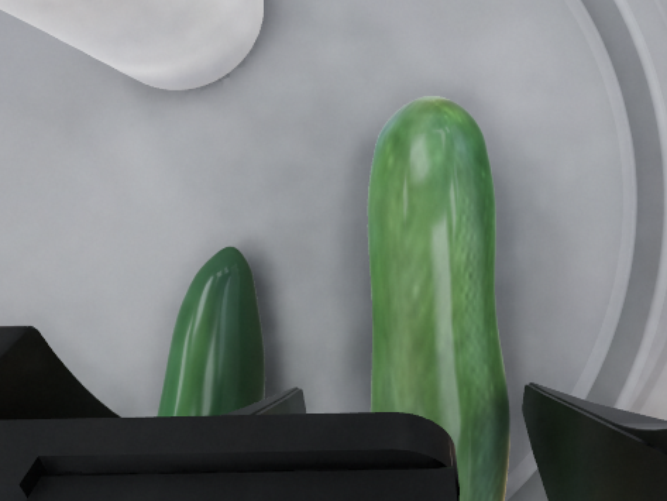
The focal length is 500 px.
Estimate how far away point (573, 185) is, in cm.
18.4
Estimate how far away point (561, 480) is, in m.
0.118
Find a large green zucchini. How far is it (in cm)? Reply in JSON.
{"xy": [425, 181], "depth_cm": 14.5}
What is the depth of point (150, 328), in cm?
18.4
